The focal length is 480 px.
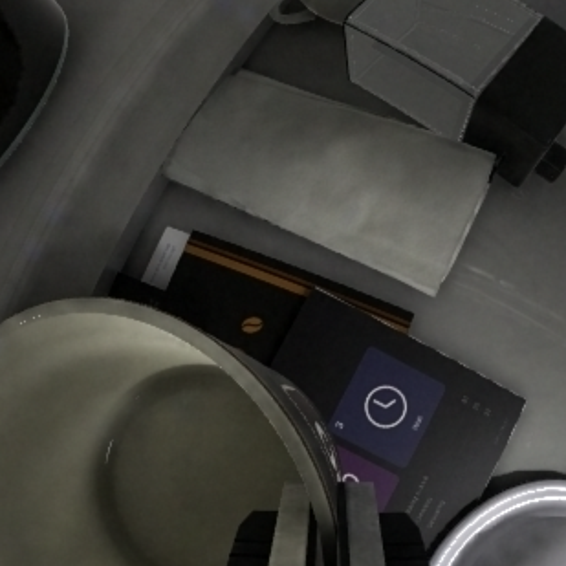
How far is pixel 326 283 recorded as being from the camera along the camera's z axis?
11.53 inches

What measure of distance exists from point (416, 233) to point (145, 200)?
0.574 ft

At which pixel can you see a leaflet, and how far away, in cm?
(237, 303), 29.6 cm

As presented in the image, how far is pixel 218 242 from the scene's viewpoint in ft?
1.011

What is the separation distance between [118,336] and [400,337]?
205 millimetres

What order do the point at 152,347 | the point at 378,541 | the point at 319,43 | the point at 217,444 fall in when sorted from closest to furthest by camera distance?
the point at 378,541, the point at 152,347, the point at 217,444, the point at 319,43

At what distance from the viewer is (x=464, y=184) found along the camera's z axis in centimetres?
27.2

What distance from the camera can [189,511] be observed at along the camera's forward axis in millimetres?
141

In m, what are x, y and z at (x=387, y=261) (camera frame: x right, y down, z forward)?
(0.061, -0.014, 0.279)

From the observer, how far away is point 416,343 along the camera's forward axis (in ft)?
0.895

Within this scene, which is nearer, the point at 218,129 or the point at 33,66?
the point at 33,66

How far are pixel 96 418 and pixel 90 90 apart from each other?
96 millimetres

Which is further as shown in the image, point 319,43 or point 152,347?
point 319,43

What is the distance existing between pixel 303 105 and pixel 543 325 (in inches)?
8.44

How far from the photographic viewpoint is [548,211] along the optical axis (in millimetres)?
295

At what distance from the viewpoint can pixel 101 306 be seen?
0.077 metres

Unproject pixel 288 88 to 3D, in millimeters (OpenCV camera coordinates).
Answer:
(1, -139, 327)

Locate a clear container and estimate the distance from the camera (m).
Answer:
[392, 46], 0.259 m

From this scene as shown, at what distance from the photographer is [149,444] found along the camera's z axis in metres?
0.148
